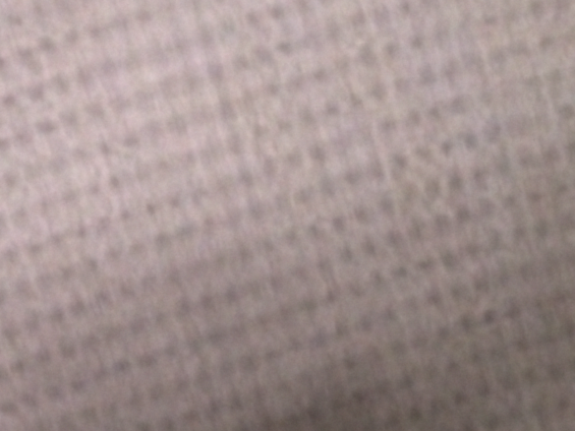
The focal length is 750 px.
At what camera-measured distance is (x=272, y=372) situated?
24.3cm

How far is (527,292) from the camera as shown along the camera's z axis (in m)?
0.257

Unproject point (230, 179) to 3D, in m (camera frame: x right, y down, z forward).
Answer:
(-0.019, -0.011, 0.244)

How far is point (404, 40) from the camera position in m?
0.255

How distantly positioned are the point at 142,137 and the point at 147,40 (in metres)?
0.030

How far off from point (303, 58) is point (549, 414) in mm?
142

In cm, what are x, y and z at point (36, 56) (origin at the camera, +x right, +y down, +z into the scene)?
(-7.9, -5.0, 23.6)

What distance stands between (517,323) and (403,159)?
6.6 cm

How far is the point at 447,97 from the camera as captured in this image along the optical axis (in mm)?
256

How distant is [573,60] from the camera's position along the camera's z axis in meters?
0.263

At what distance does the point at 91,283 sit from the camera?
0.235m

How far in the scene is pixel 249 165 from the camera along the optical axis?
245 millimetres

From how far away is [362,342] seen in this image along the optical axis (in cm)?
24.8

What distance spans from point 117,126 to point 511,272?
136 mm

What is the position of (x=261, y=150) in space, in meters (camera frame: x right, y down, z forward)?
(-0.009, -0.020, 0.246)

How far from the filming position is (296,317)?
24.5cm

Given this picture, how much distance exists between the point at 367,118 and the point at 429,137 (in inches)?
0.83

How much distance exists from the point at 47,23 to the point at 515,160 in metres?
0.156
